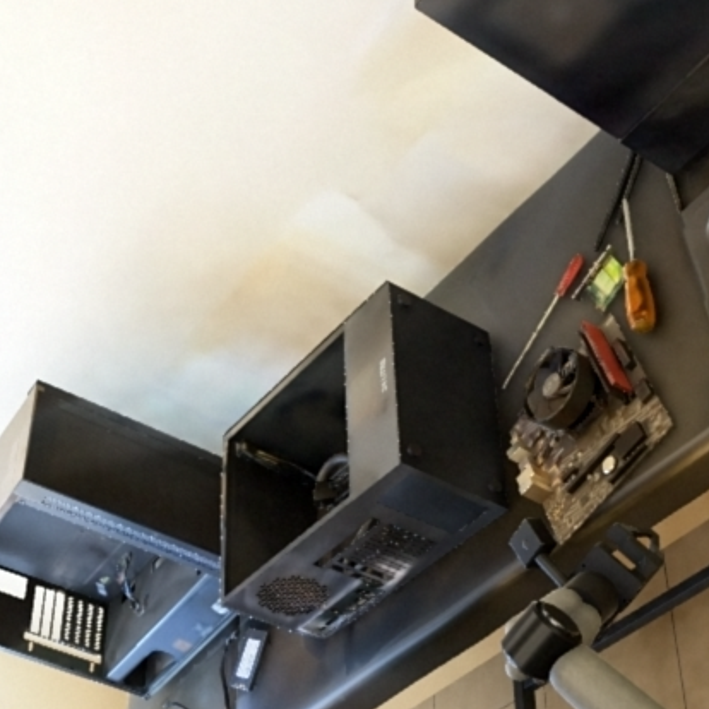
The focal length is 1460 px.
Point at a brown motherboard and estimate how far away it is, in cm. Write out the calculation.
Location: (615, 420)
Edges: (518, 485), (636, 359)
Apparent size = √((636 - 518)² + (485 - 359)²) = 173 px
Actual size ≈ 21.5 cm
Distance from the camera = focal length · actual size / apparent size = 1460 · 21.5 / 173 = 181.4 cm
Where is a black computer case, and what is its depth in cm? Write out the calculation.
Location: (391, 398)
Edges: (221, 607), (491, 353)
Apparent size = √((491 - 221)² + (607 - 353)²) = 371 px
Actual size ≈ 53.0 cm
Distance from the camera = focal length · actual size / apparent size = 1460 · 53.0 / 371 = 208.6 cm
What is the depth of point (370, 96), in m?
2.062
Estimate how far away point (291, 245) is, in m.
2.298
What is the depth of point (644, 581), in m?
1.544
